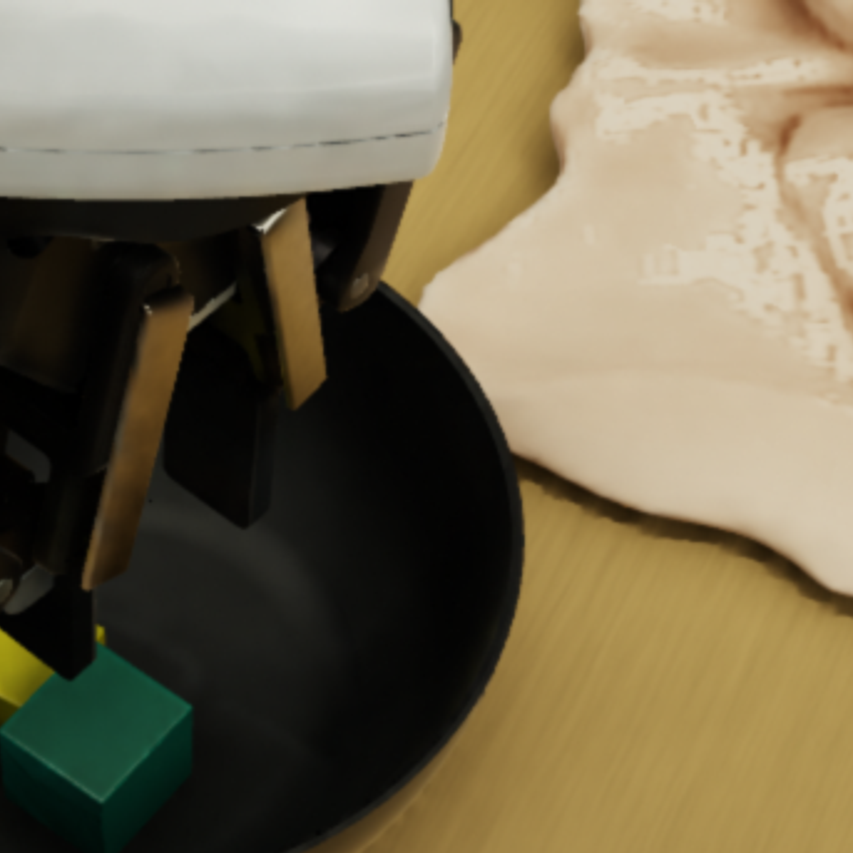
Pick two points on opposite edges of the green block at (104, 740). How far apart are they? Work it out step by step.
Physical size: about 4.0 cm
Edge pixels: (34, 817), (159, 681)
Apparent size = sqrt((159 - 34)^2 + (817 - 681)^2) = 185 px
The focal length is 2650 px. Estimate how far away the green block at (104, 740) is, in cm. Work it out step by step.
Depth = focal length * physical size / apparent size = 2650 * 4.0 / 185 = 57.3 cm
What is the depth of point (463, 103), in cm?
68.6
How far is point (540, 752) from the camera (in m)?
0.575
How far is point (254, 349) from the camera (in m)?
0.460
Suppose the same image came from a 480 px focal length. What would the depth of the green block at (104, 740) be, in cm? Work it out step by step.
Depth = focal length * physical size / apparent size = 480 * 4.0 / 185 = 10.4 cm
